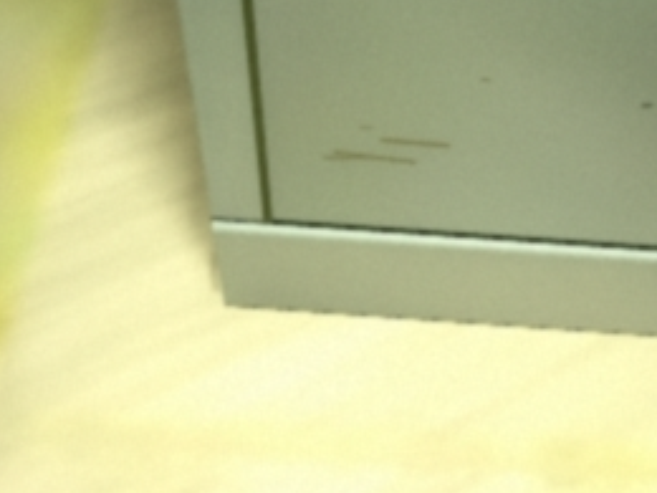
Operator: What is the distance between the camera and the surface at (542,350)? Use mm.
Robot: 311 mm
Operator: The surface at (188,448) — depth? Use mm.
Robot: 294 mm
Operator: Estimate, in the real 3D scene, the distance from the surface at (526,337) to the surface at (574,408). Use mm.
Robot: 26 mm
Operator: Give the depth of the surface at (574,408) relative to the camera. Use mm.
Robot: 300 mm
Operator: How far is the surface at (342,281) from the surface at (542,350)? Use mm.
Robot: 61 mm
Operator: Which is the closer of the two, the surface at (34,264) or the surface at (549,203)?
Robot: the surface at (549,203)
